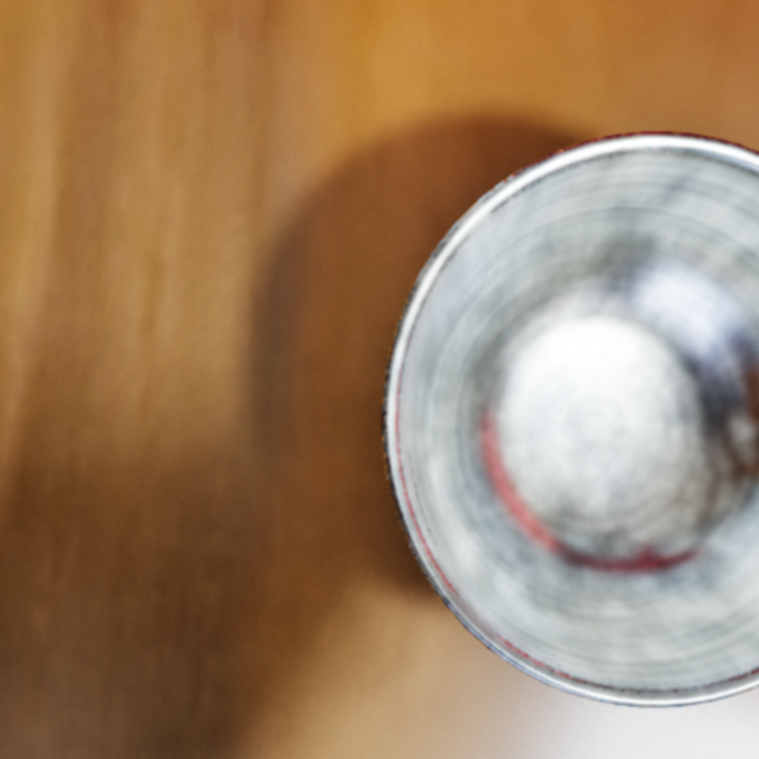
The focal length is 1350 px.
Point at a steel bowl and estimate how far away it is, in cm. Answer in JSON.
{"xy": [643, 480], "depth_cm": 32.7}
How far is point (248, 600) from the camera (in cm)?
32.4
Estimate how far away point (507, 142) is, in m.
0.328
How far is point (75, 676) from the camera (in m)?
0.319
